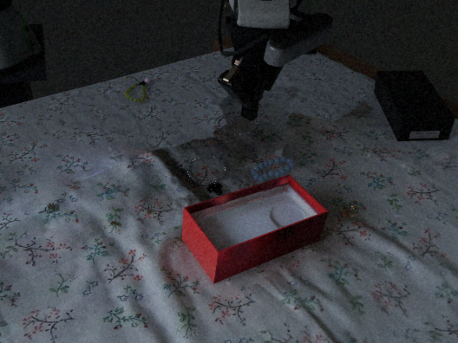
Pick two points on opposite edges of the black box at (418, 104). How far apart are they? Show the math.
Real size ≈ 12.8 cm
Endpoints: (380, 106), (445, 104)
Size in pixels = √((445 - 380)² + (106 - 104)²) = 65 px
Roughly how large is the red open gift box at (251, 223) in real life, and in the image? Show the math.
Real size ≈ 19.3 cm
Endpoints: (189, 249), (314, 198)
Size in pixels = √((314 - 189)² + (249 - 198)²) = 135 px
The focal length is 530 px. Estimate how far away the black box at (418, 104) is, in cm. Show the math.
Distance = focal length · real size / size in pixels = 530 · 12.8 / 65 = 104.4 cm
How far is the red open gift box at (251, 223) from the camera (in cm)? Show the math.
Distance = focal length · real size / size in pixels = 530 · 19.3 / 135 = 75.8 cm
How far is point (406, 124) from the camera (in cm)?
96.7
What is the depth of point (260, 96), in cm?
80.5
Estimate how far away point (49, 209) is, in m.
0.761
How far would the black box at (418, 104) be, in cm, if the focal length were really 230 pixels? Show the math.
Distance = focal length · real size / size in pixels = 230 · 12.8 / 65 = 45.3 cm
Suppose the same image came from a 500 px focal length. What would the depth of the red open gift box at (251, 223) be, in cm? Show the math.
Distance = focal length · real size / size in pixels = 500 · 19.3 / 135 = 71.5 cm
